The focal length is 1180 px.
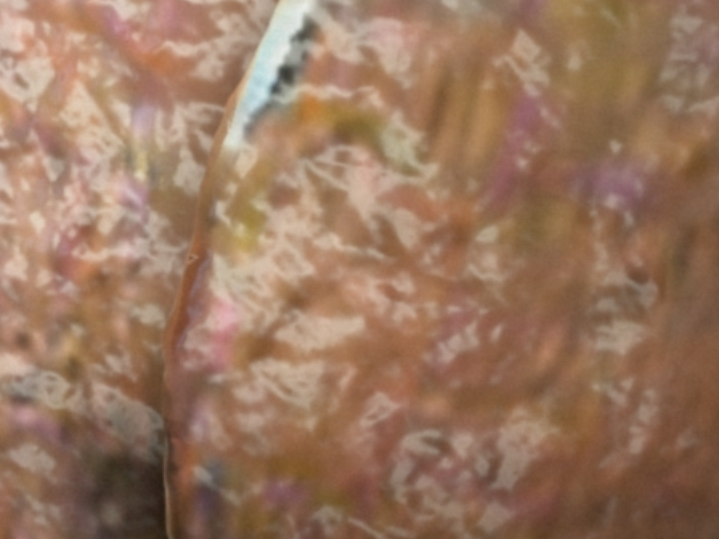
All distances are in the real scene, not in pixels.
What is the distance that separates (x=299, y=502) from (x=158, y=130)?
0.037m

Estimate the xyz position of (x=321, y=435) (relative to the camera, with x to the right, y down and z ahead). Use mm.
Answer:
(-3, 15, 103)

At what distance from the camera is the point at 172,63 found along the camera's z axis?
0.109m

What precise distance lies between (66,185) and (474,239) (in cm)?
4.1

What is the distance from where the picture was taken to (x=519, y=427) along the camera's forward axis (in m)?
0.104

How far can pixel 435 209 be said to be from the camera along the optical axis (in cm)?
9.8

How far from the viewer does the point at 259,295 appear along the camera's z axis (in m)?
0.101

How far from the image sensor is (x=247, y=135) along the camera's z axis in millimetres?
98

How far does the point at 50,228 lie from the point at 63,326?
0.010 metres

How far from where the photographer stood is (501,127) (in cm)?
9.7

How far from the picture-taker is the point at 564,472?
105mm

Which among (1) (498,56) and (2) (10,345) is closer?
(1) (498,56)

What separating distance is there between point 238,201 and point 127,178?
0.062 ft

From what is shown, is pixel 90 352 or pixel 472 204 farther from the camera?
pixel 90 352

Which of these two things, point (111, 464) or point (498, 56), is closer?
point (498, 56)

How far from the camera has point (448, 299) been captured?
100 mm

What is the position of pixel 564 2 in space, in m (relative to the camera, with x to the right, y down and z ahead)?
(0.017, -0.022, 0.096)

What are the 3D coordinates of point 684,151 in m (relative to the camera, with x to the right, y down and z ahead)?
(0.027, -0.010, 0.099)

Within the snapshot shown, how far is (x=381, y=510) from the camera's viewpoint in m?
0.106

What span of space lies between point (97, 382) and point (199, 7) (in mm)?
39
